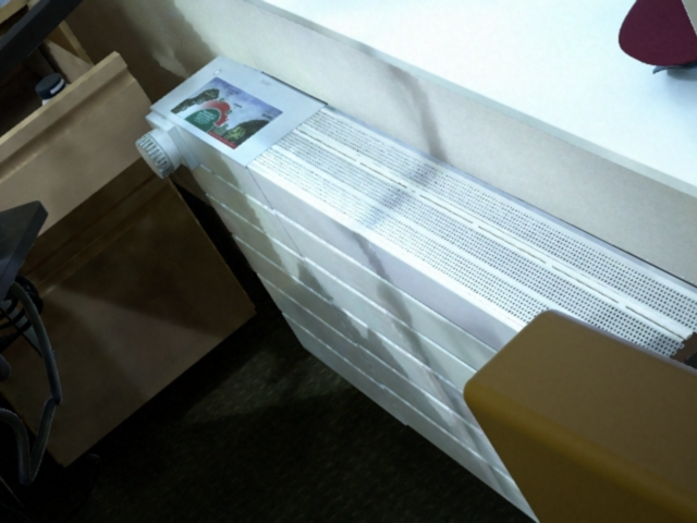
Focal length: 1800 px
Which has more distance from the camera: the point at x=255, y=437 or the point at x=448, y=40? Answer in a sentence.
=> Looking at the point at x=448, y=40 and the point at x=255, y=437, the one further back is the point at x=255, y=437.
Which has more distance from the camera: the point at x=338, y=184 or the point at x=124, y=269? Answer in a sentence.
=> Looking at the point at x=124, y=269 and the point at x=338, y=184, the one further back is the point at x=124, y=269.
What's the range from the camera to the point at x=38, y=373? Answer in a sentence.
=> The camera sees the point at x=38, y=373 at a depth of 8.8 feet.
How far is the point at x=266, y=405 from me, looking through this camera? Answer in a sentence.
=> In camera coordinates, the point at x=266, y=405 has a depth of 9.1 feet.
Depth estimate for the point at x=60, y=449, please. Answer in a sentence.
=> From the viewpoint of this photo, the point at x=60, y=449 is 9.0 feet away.
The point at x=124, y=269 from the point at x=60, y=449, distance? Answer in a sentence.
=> The distance separating the point at x=124, y=269 and the point at x=60, y=449 is roughly 1.0 feet.
